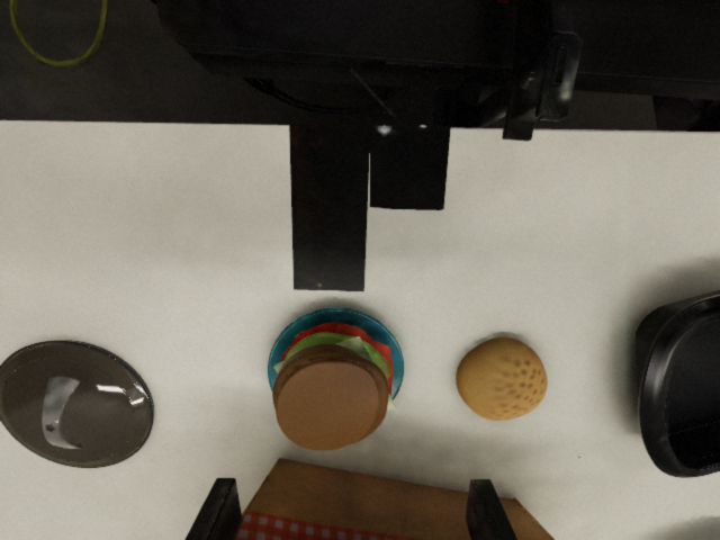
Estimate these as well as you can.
**Question:** What's the lateral misalignment of the brown disc at pixel [320, 401] relative to the jaws?
Options: 2 cm left | 2 cm right
**Answer:** 2 cm left

**Question:** Is 7 cm more than the distance from the fingertips to the toy burger bun at pixel [516, 374]?
Options: Yes | No
**Answer:** No

**Question:** In the wrist camera's image, what's the vertical gap between the burger patty at pixel [317, 354] and the gripper's pointing direction? No need to be exact.
**Answer:** 2 cm up

**Question:** How far to the left or right of where the gripper is pointing is the burger tomato at pixel [387, 356]?
Options: 2 cm right | 2 cm left
**Answer:** 2 cm right

**Question:** Does the burger patty at pixel [317, 354] sit on the left-hand side of the gripper in this picture?
Options: Yes | No
**Answer:** Yes

**Question:** Give the depth of the burger patty at pixel [317, 354] relative to the camera.
Options: 155 cm | 73 cm | 34 cm | 16 cm
**Answer:** 16 cm

